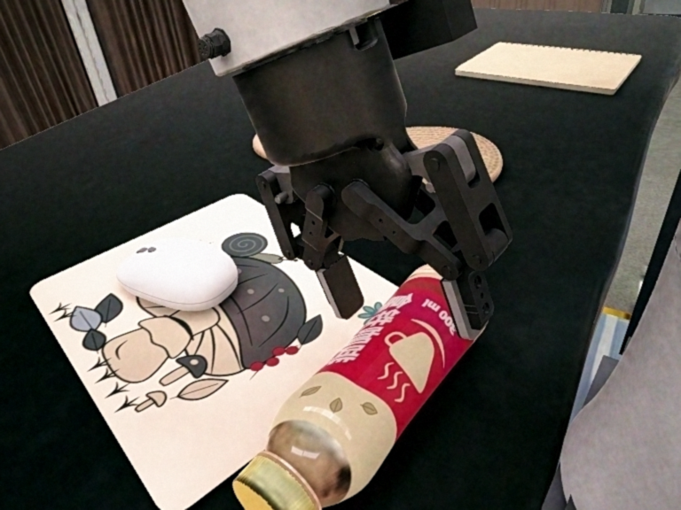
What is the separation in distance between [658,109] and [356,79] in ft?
1.83

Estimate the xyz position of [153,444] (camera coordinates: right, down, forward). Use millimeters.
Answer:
(-106, 108, 300)

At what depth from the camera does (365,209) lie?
25.4 cm

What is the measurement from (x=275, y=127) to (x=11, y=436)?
250mm

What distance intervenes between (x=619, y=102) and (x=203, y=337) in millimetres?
576

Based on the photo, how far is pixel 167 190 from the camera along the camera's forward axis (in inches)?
21.85

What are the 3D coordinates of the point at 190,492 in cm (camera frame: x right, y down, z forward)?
(-7.8, 12.4, 27.4)

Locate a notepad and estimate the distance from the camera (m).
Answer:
(599, 69), 0.721 m

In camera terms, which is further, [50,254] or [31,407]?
[50,254]

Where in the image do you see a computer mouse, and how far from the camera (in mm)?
(185, 259), 391 mm

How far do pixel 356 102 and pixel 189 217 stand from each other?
12.35 inches

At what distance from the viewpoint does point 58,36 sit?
1.23m

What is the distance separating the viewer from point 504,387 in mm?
316

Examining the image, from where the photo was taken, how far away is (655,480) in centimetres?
19.9

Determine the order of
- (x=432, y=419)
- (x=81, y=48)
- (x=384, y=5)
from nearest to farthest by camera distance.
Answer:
(x=384, y=5) < (x=432, y=419) < (x=81, y=48)

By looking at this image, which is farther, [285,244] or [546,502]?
[285,244]

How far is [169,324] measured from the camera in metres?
0.38

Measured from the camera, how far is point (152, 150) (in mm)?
644

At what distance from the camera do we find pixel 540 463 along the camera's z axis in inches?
10.83
